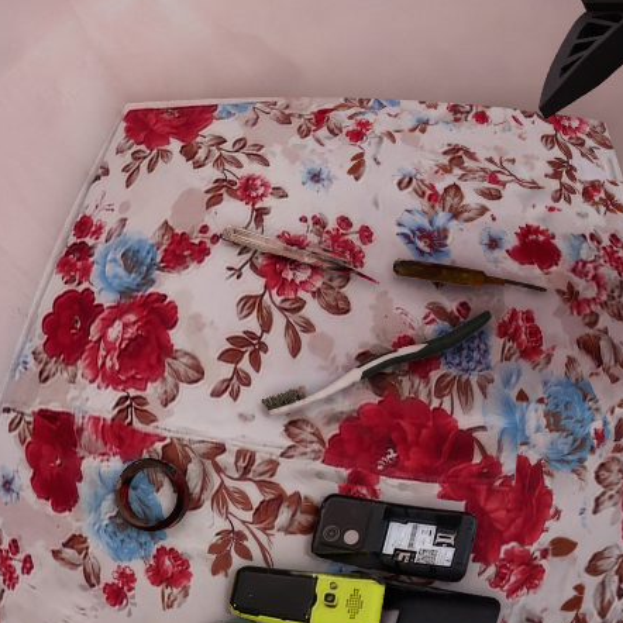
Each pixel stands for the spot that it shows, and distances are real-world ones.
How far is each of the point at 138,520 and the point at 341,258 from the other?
0.261m

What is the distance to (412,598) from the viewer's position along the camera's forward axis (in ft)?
0.898

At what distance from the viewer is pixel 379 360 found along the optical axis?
34.3 centimetres

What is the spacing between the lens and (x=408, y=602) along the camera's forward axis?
0.273m

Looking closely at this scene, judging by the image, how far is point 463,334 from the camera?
34.4cm

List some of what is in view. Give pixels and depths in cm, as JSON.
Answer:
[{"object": "brown screwdriver", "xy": [413, 269], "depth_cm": 37.1}, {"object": "yellow phone", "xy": [291, 594], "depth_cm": 27.6}, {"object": "open black phone", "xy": [434, 553], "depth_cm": 28.3}]

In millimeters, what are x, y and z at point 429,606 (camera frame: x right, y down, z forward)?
(84, 199, 270)

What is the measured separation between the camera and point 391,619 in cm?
26.9

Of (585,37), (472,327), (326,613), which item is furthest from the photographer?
(472,327)

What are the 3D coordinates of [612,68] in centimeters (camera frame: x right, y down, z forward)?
(16.2, -12.1, 18.8)

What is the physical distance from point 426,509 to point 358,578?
2.55 inches

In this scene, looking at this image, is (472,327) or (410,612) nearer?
(410,612)

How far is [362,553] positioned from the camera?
0.288m

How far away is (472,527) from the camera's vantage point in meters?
0.286

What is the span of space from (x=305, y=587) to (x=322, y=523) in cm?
4.6

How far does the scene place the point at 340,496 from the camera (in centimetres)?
30.7

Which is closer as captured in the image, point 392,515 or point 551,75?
point 551,75
